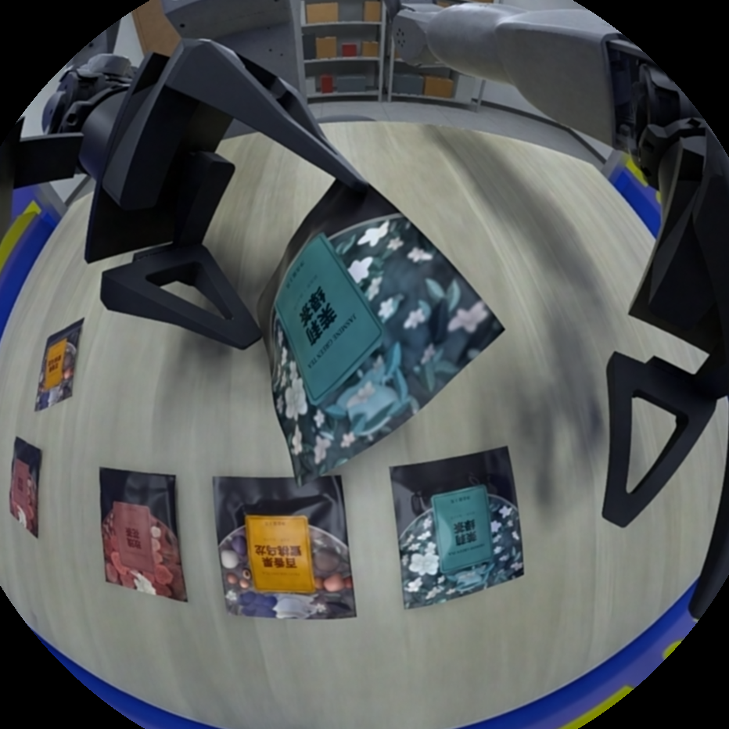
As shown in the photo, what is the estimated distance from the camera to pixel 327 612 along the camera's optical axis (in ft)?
0.414

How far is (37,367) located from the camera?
0.591 ft

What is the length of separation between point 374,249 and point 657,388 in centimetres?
14.0

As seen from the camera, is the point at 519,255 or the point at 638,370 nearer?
the point at 638,370

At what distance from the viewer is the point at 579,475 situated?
159mm

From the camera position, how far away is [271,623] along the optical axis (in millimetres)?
121

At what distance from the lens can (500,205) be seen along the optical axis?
269mm

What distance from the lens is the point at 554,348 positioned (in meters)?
0.199

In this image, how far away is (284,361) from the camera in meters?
0.106

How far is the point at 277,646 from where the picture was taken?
4.50 inches

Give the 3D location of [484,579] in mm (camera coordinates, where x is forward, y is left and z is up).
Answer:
(134, -74, -131)

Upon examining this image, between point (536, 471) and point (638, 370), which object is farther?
point (536, 471)

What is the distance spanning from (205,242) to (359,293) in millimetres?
240

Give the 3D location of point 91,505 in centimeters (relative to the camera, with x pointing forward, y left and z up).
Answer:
(13.8, 21.6, -11.2)

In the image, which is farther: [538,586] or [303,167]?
[303,167]

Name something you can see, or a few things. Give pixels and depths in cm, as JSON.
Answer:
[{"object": "packet", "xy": [391, 350], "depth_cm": 7.2}]

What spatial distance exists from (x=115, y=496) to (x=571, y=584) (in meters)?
0.332

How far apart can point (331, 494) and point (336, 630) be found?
9.0cm
